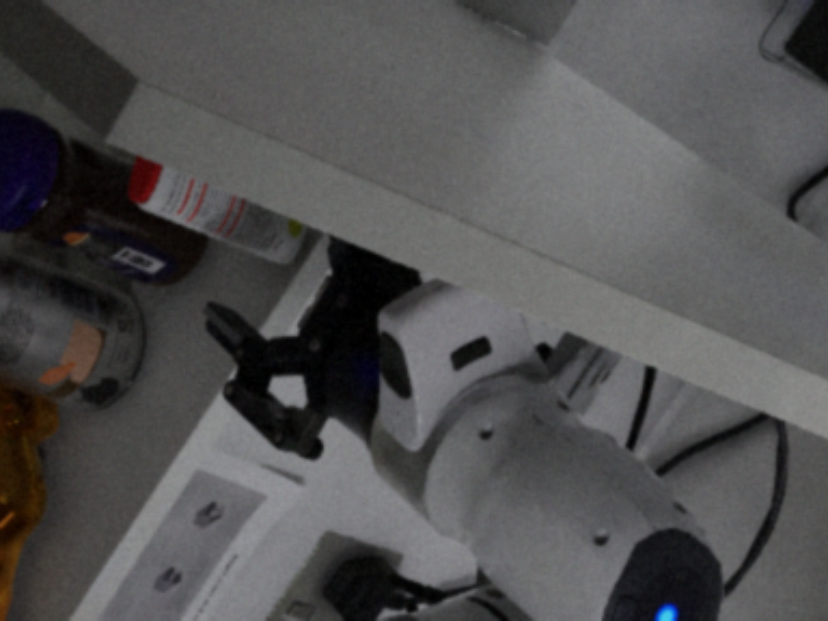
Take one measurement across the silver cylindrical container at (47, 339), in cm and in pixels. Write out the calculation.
Actual size ≈ 7.2 cm
Edge pixels: (28, 393), (71, 271)
Size in pixels = sqrt((71 - 28)^2 + (393 - 271)^2) = 129 px
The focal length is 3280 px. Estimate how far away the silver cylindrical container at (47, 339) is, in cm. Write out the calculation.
Depth = focal length * actual size / size in pixels = 3280 * 7.2 / 129 = 183.1 cm
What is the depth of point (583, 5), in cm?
218.4
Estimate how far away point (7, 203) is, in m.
1.74
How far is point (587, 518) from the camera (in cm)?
145.0
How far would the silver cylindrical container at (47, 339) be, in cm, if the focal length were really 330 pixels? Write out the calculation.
Depth = focal length * actual size / size in pixels = 330 * 7.2 / 129 = 18.4 cm
